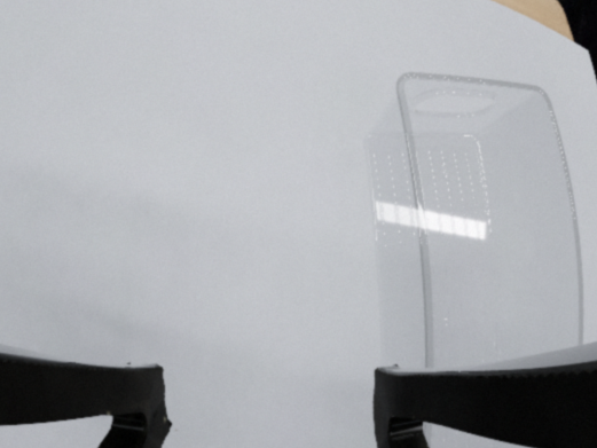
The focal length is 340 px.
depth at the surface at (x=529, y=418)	2.2 cm
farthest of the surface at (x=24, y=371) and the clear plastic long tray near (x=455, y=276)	the clear plastic long tray near (x=455, y=276)
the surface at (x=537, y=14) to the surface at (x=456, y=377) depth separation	24.2 cm
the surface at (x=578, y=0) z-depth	72.4 cm
